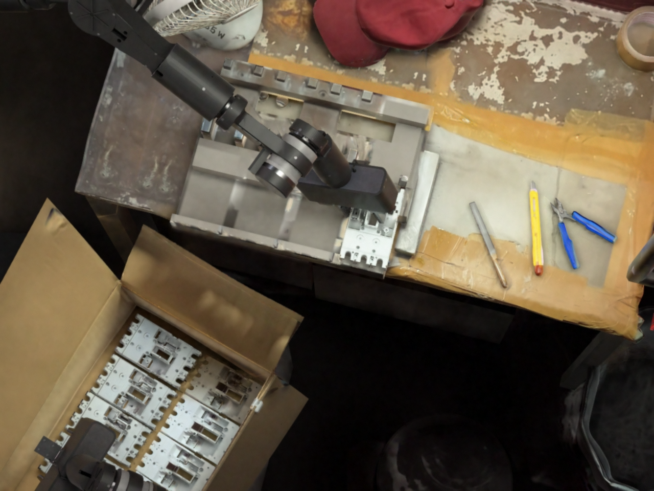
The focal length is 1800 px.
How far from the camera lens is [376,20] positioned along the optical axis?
2.865m

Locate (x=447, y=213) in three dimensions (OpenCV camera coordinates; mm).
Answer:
(193, -52, 2883)

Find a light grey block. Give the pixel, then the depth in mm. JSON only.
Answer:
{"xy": [424, 183], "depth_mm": 2871}

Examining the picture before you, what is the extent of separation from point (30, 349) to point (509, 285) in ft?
2.609

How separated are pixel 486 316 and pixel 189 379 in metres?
0.586

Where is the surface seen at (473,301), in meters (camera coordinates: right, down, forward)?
(0.267, 0.102, 3.272)

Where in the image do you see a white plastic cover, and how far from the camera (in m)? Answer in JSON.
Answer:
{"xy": [120, 369], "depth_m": 3.107}

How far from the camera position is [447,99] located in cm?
292.7

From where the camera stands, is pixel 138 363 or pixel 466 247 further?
pixel 138 363

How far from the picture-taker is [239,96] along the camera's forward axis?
8.159 feet

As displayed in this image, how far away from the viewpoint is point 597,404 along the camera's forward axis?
3538mm

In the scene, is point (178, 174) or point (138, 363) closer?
point (178, 174)

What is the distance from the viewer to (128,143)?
2.925 metres

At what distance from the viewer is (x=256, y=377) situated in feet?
10.232

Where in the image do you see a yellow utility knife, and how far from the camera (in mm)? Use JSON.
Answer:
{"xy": [539, 261], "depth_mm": 2853}

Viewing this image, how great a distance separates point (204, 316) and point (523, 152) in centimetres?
58.7

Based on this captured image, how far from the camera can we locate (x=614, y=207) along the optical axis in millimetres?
2880

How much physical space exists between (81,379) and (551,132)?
91.3cm

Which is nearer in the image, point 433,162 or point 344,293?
point 433,162

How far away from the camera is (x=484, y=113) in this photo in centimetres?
292.2
